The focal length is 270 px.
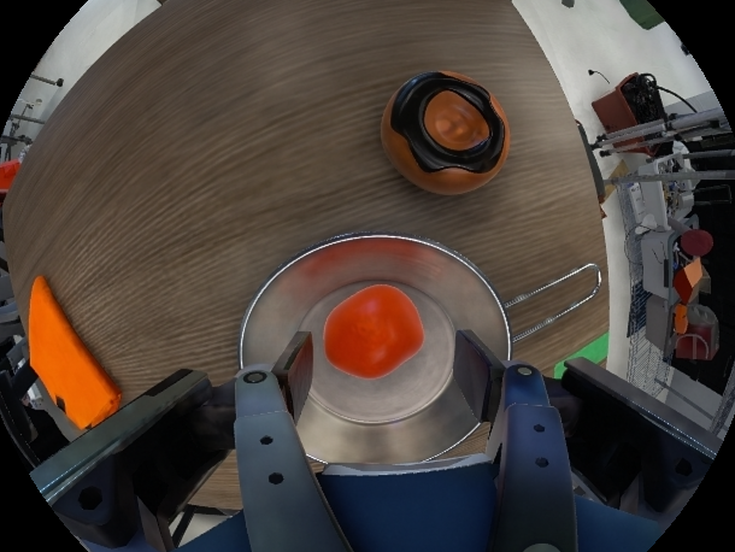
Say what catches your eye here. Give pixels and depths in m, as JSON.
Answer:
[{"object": "orange cloth", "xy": [88, 401], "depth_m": 0.136}, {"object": "cable basket", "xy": [612, 103], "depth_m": 0.601}]

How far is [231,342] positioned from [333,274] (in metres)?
0.08

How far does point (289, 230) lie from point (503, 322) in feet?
0.37

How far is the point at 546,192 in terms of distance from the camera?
5.03 inches

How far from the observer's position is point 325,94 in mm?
117

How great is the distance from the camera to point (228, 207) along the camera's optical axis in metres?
0.13

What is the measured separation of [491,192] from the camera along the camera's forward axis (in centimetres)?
12.8

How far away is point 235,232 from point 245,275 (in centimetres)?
2.4

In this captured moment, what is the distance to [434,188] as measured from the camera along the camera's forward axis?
0.12 meters

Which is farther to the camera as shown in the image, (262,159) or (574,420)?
(262,159)

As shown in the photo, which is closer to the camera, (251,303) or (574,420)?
(574,420)

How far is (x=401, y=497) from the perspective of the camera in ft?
0.11

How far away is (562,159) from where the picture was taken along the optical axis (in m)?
0.12

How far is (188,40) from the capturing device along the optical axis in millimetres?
103

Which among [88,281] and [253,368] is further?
[88,281]

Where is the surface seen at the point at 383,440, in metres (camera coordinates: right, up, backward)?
(0.010, -0.099, -0.142)

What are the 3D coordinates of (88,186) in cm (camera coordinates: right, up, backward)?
(-21.2, 6.8, -11.8)

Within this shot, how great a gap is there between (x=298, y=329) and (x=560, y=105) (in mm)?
212
